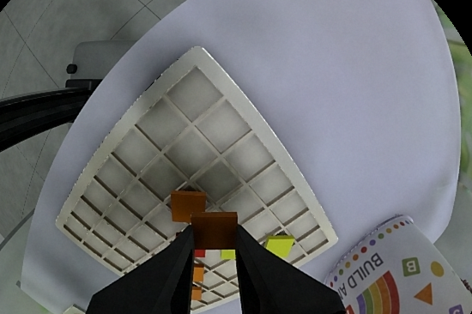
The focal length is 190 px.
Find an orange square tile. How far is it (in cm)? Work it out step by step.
Position in the image: (209, 233)
Opposite edges: (193, 230), (235, 230)
Size in the image = 235 - 193 = 42 px
True size ≈ 2.4 cm
Depth = focal length × true size / size in the image = 190 × 2.4 / 42 = 10.9 cm
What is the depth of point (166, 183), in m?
0.142
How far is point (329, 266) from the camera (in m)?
0.210
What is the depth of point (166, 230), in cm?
16.3
